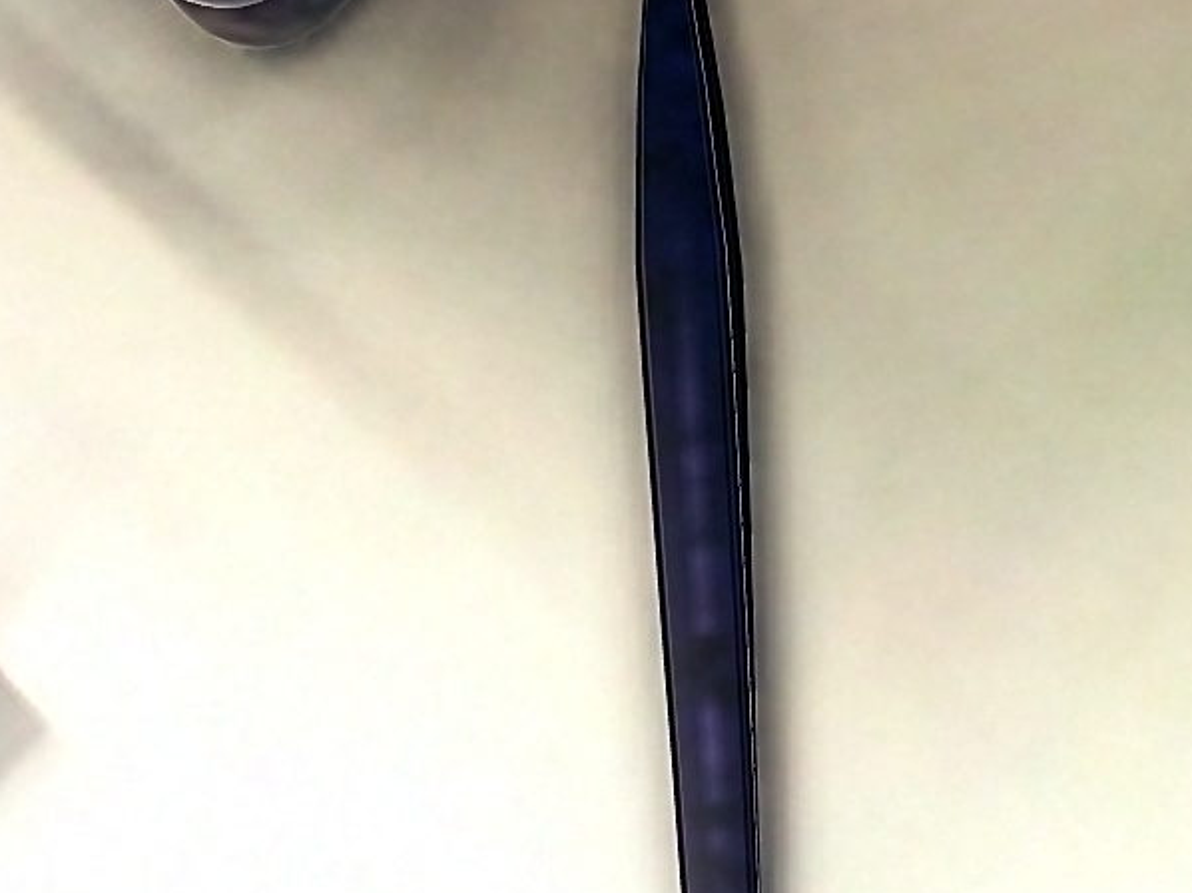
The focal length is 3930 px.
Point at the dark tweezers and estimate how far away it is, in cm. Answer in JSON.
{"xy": [714, 874], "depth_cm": 41.4}
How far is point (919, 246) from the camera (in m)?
0.440
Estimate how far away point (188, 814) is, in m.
0.441
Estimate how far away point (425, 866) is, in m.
0.430
